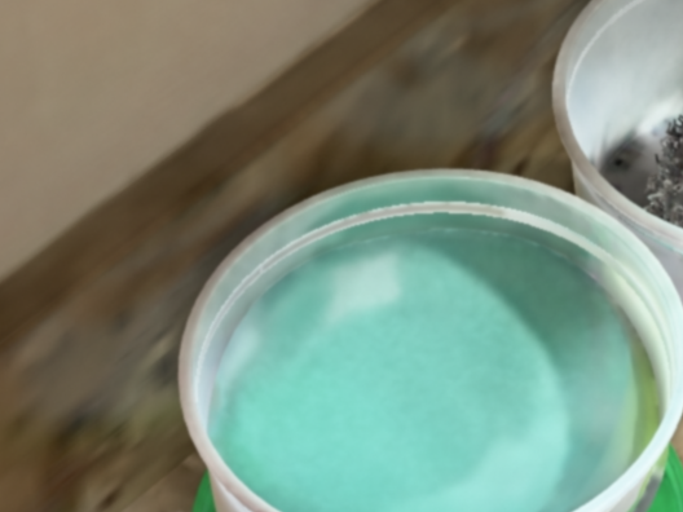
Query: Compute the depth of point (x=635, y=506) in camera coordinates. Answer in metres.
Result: about 0.744m
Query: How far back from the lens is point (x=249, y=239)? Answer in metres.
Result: about 0.767m
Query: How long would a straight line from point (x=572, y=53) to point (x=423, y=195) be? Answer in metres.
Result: about 0.066m
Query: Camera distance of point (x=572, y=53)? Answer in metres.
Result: about 0.822m
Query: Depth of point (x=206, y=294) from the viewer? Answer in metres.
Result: about 0.756m
